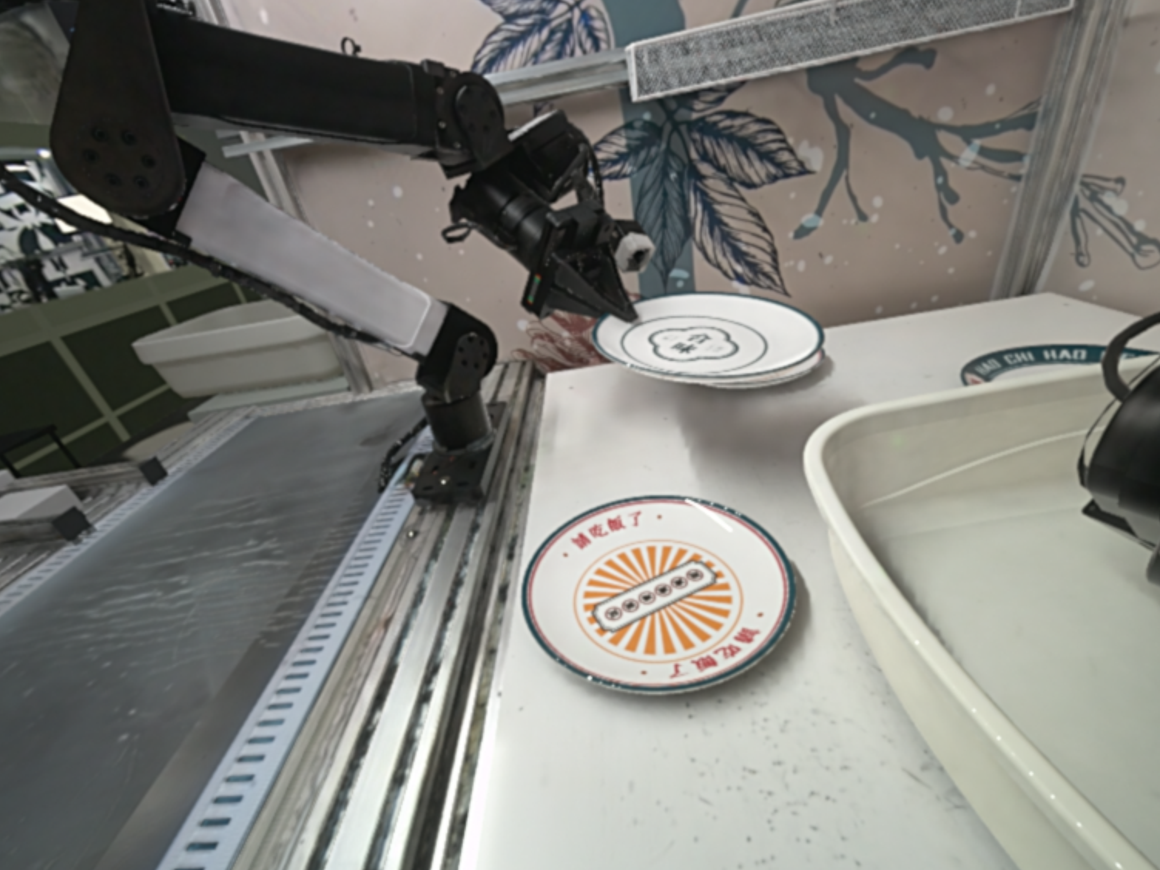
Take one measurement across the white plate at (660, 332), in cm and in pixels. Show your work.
Actual size ≈ 17.7 cm
Edge pixels: (592, 337), (824, 337)
Size in the image = 824 - 592 = 232 px
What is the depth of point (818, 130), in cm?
65.5
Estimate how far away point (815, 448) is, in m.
0.30
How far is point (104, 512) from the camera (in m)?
0.63
